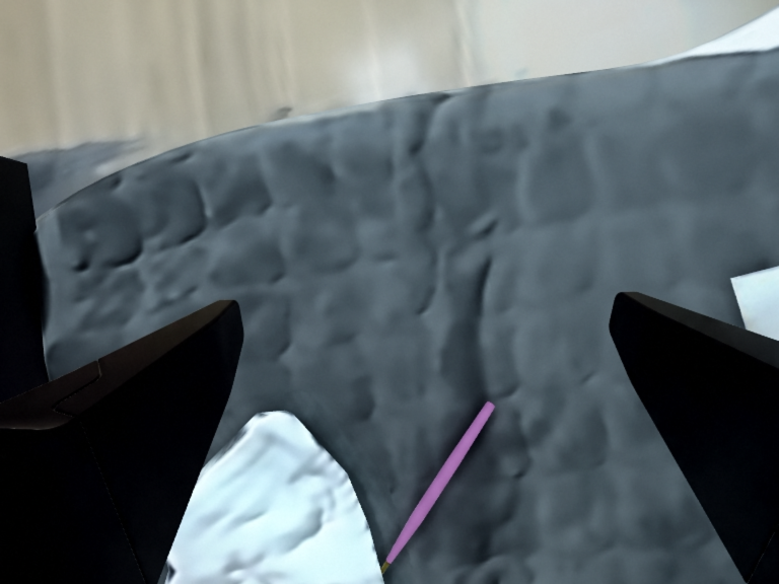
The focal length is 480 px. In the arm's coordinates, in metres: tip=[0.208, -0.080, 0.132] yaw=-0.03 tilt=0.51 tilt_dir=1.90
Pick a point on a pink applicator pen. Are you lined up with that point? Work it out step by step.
Pink applicator pen: at (454, 458)
Spot straight below the gripper: (459, 301)
Offset right in the picture ≈ -0.003 m
Offset up in the picture ≈ -0.089 m
Picture right, in the arm's axes = (cos(yaw), sin(yaw)) = (cos(-0.03), sin(-0.03)) = (1.000, -0.030)
Picture up, in the arm's axes = (-sin(yaw), cos(yaw)) = (0.030, 1.000)
Move = offset right * picture right + offset up * picture up = -0.003 * (1.000, -0.030) + (-0.089) * (0.030, 1.000) = (-0.006, -0.089) m
New position = tip + move = (0.208, -0.080) + (-0.006, -0.089) = (0.202, -0.169) m
Length of the move = sqrt((-0.006)^2 + (-0.089)^2) = 0.089 m
Lined up (within 0.02 m)? 0.089 >= 0.02, so no
